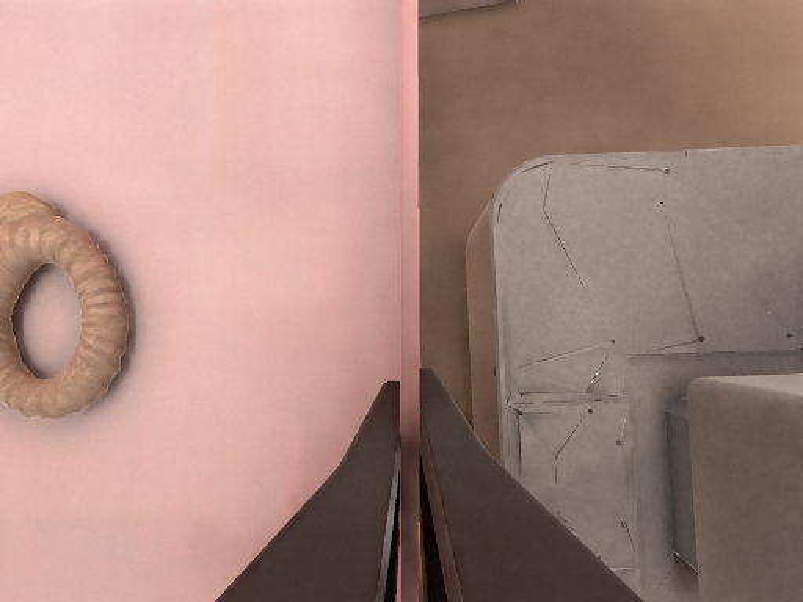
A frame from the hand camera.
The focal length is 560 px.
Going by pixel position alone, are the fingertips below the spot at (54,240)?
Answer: yes
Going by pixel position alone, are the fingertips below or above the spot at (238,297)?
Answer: below
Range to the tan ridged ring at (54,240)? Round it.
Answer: around 19 cm
